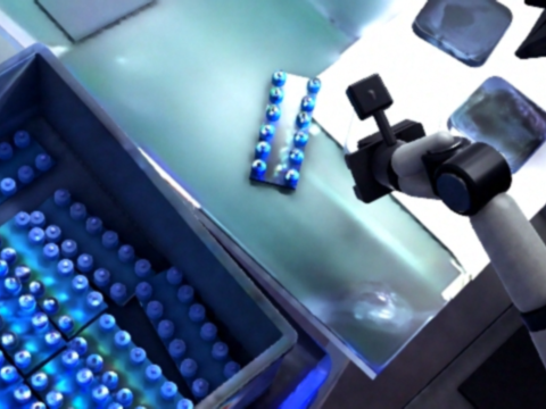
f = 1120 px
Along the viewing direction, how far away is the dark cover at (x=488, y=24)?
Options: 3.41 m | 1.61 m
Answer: 1.61 m
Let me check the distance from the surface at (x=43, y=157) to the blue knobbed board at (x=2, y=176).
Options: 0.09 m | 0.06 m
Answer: 0.06 m
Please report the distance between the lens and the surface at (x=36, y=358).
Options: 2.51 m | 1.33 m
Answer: 1.33 m
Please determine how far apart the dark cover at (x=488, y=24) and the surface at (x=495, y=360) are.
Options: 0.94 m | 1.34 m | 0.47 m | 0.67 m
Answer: 0.67 m
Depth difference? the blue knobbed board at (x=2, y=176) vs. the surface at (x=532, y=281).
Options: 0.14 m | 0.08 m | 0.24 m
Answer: 0.24 m
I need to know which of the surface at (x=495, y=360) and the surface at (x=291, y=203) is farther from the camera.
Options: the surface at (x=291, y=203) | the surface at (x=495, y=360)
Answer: the surface at (x=495, y=360)
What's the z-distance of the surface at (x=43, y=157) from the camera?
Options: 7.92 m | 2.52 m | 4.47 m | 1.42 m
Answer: 1.42 m
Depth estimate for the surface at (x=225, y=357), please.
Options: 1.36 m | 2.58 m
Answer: 1.36 m
